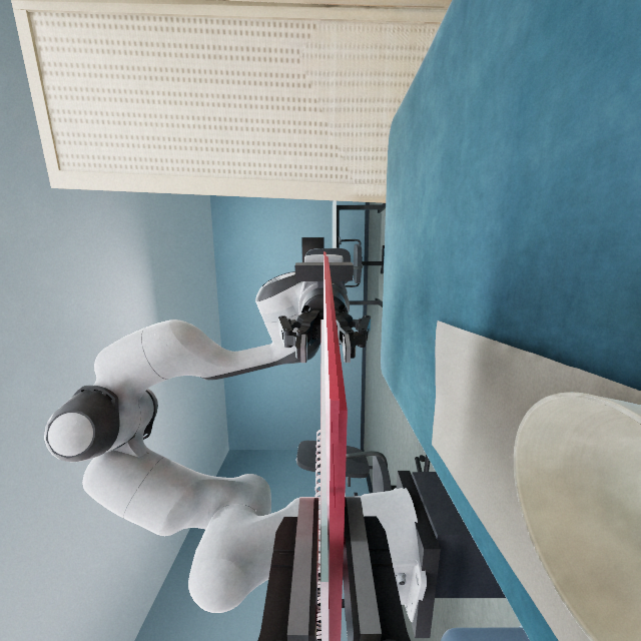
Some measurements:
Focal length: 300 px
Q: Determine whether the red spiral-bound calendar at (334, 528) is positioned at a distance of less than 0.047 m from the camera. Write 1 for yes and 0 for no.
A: 0
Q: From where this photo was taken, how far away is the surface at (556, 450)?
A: 0.187 m
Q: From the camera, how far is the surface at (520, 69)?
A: 0.273 m
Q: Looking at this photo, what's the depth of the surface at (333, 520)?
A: 0.085 m
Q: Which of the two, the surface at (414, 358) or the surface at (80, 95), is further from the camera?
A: the surface at (80, 95)
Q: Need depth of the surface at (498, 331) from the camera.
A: 0.310 m
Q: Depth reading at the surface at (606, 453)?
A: 0.175 m
